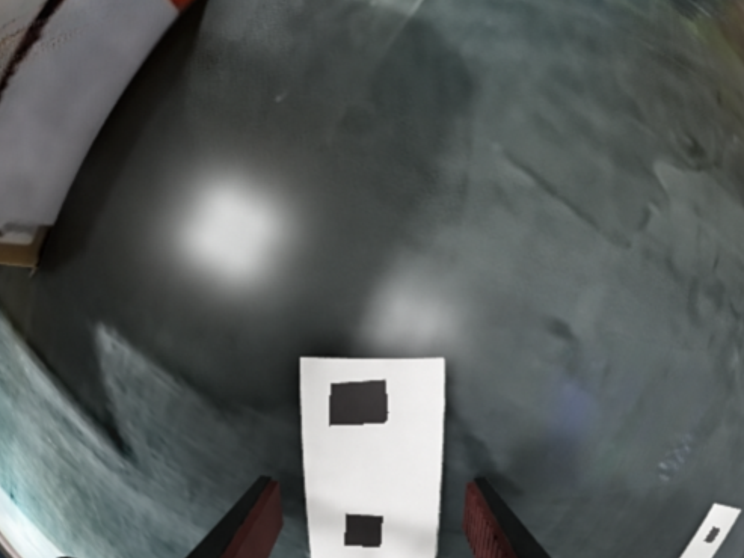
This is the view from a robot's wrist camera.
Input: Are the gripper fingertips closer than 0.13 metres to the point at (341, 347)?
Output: yes
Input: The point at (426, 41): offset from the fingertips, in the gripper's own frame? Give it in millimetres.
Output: 24 right; 194 up; 5 forward
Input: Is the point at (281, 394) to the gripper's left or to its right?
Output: left
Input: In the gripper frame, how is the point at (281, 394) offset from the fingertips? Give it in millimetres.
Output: 34 left; 42 up; 6 forward
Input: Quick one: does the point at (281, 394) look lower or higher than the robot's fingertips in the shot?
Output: higher
